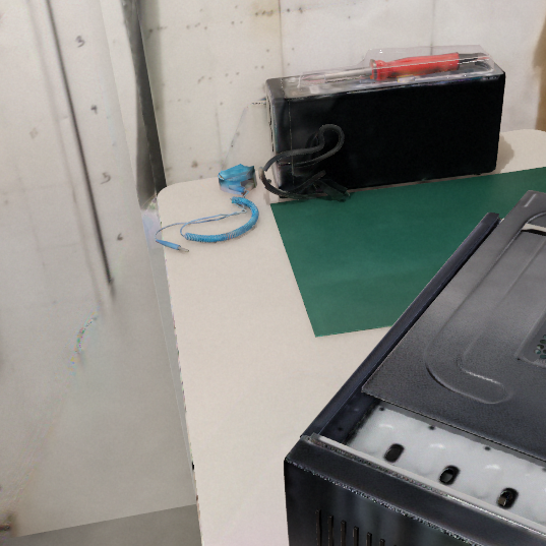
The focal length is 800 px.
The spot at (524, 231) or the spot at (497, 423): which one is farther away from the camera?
The spot at (524, 231).
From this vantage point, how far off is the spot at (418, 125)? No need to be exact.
109 centimeters.
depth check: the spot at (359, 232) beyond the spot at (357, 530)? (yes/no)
Yes.
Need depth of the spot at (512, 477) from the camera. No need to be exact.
48 centimeters.
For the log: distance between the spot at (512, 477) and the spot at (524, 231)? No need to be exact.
28 centimeters.
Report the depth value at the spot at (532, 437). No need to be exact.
50 centimeters.
